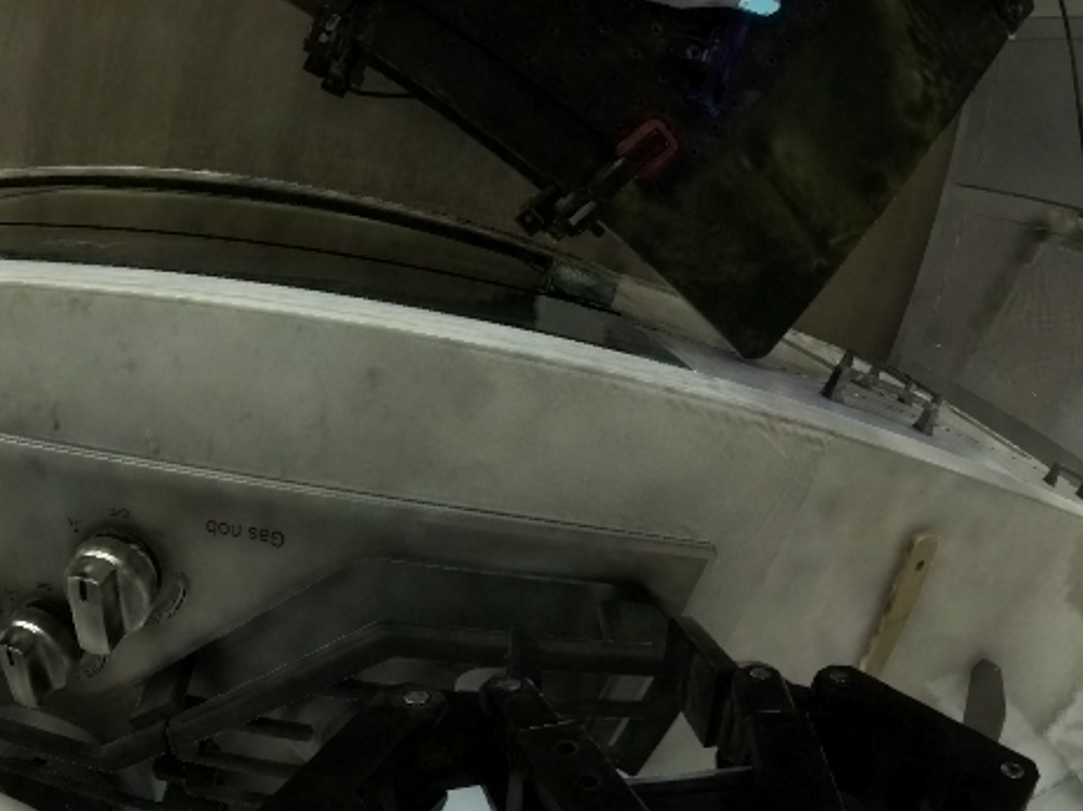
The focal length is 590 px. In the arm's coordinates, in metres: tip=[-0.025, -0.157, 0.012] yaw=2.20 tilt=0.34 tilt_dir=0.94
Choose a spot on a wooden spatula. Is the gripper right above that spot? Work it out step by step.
Wooden spatula: pixel (875, 657)
Going straight down, the gripper lands at: (541, 487)
Gap right in the picture ≈ 0.244 m
Gap up in the picture ≈ -0.141 m
Picture right, in the arm's axes = (cos(yaw), sin(yaw)) = (cos(2.20), sin(2.20)) = (-0.589, 0.808)
Picture up, in the arm's axes = (-sin(yaw), cos(yaw)) = (-0.808, -0.589)
Move = gap right × picture right + gap up × picture up = 0.244 × (-0.589, 0.808) + (-0.141) × (-0.808, -0.589) = (-0.030, 0.280) m
New position = tip + move = (-0.025, -0.157) + (-0.030, 0.280) = (-0.055, 0.123) m
Distance to move = √((-0.030)² + 0.280²) = 0.282 m
Lined up (within 0.02 m)? 0.282 ≥ 0.02, so no
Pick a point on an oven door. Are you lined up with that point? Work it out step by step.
Oven door: pixel (547, 263)
Going straight down, the gripper lands at: (541, 487)
Gap right in the picture ≈ 0.046 m
Gap up in the picture ≈ 0.062 m
Picture right, in the arm's axes = (cos(yaw), sin(yaw)) = (cos(2.20), sin(2.20)) = (-0.589, 0.808)
Picture up, in the arm's axes = (-sin(yaw), cos(yaw)) = (-0.808, -0.589)
Move = gap right × picture right + gap up × picture up = 0.046 × (-0.589, 0.808) + 0.062 × (-0.808, -0.589) = (-0.077, 0.001) m
New position = tip + move = (-0.025, -0.157) + (-0.077, 0.001) = (-0.102, -0.156) m
Distance to move = √((-0.077)² + 0.001²) = 0.077 m
Lined up (within 0.02 m)? 0.077 ≥ 0.02, so no
